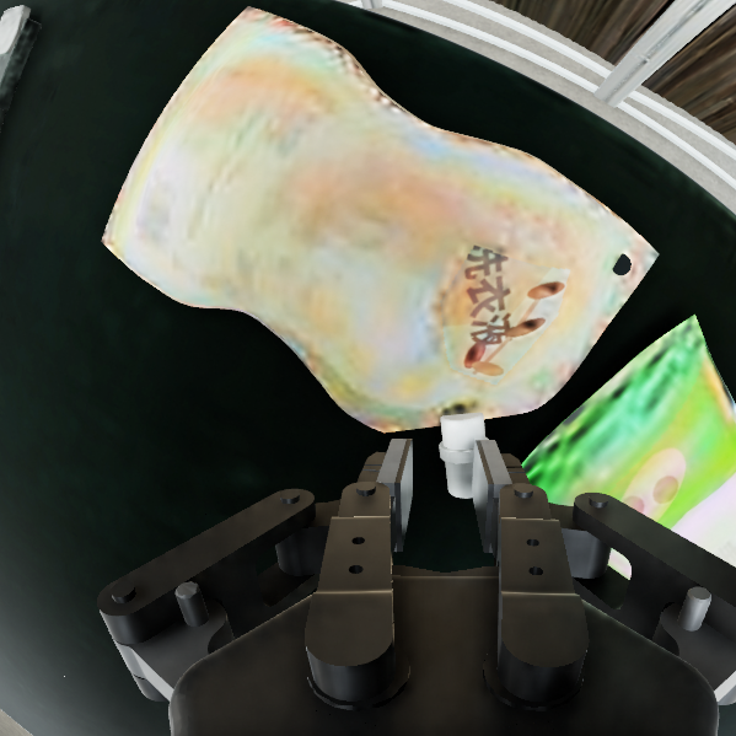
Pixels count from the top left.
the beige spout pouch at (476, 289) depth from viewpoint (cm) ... 13.2
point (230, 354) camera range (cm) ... 17.5
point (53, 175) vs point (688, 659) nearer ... point (688, 659)
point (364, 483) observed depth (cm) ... 11.2
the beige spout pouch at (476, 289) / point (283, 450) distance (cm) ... 9.8
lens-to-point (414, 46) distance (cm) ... 14.2
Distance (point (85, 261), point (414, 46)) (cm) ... 16.3
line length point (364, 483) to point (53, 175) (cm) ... 20.9
